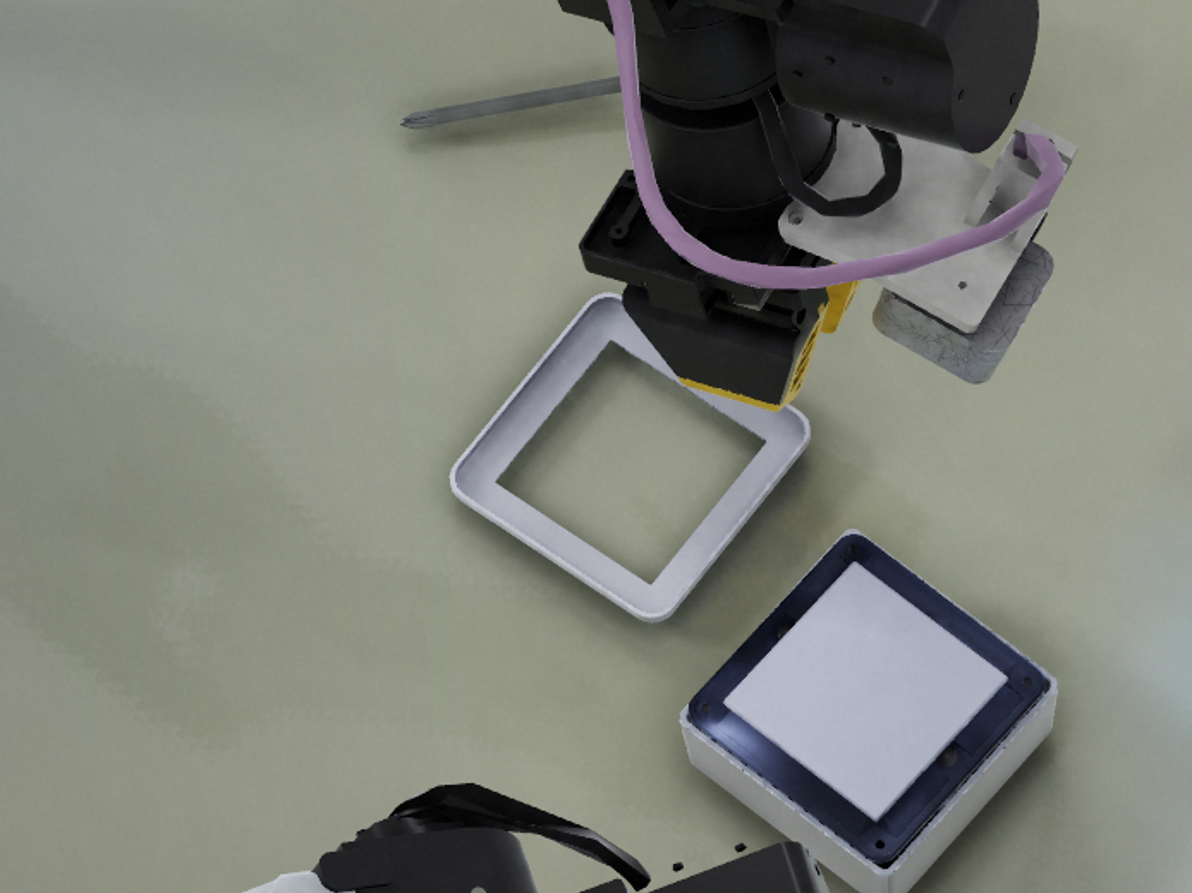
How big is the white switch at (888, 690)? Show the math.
Physical span ≈ 9.0 cm
Edge pixels: (781, 831), (956, 602)
Span in the image = √((956 - 781)² + (831 - 602)²) = 288 px
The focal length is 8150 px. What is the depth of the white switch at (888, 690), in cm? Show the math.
Distance = focal length · physical span / span in the image = 8150 · 9.0 / 288 = 254.7 cm
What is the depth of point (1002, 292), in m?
2.455
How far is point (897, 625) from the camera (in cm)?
254.5
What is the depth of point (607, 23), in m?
2.378
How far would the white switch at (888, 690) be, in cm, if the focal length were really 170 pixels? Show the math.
Distance = focal length · physical span / span in the image = 170 · 9.0 / 288 = 5.3 cm
